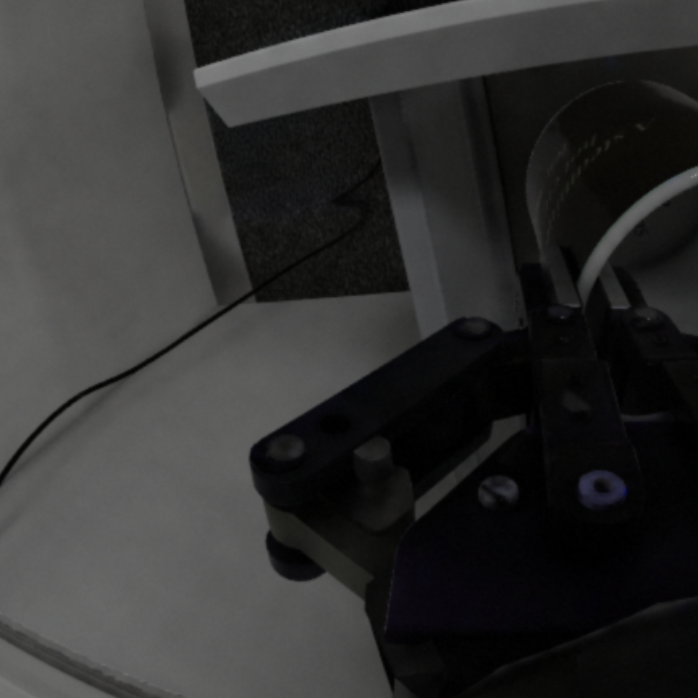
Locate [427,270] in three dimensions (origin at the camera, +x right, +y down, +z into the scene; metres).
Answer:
(0.030, -0.030, 0.230)

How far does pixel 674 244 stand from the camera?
0.222 m

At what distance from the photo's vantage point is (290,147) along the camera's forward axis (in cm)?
105.5

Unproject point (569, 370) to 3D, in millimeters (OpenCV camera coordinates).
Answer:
(36, 4, 96)

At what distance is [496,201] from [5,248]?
2.242 feet

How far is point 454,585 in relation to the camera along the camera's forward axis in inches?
2.71

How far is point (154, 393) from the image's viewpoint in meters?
0.849

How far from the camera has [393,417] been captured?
0.098m

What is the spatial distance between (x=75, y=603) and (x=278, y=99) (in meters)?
0.499

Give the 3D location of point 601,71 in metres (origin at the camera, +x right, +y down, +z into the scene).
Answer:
(0.109, -0.119, 0.227)

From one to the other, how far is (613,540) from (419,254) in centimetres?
17.2

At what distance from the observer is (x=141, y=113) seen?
92.9 cm

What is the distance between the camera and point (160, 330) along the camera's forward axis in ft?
3.250

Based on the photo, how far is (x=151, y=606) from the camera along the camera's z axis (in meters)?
0.468

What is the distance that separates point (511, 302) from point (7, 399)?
68.0 cm

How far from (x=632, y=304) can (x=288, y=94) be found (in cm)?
10.7

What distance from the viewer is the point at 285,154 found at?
3.492 ft

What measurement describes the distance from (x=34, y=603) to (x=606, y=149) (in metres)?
0.582
